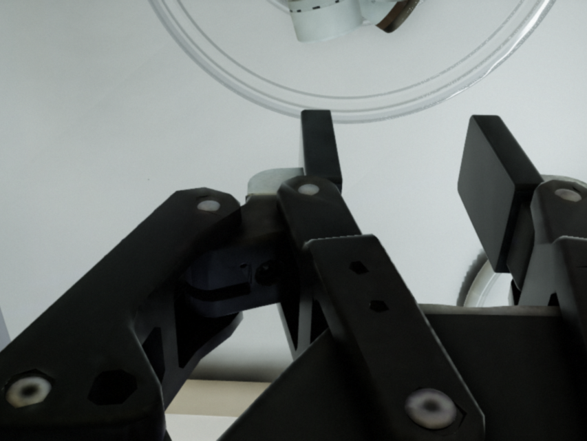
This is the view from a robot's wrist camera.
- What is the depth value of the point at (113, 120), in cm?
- Roughly 27.8 cm.
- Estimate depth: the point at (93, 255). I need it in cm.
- The depth is 31.1 cm.
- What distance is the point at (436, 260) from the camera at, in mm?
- The depth is 300 mm.
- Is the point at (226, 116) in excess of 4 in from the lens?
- yes
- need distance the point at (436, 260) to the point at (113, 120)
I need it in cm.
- Approximately 15.2 cm.
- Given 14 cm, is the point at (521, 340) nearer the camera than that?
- yes
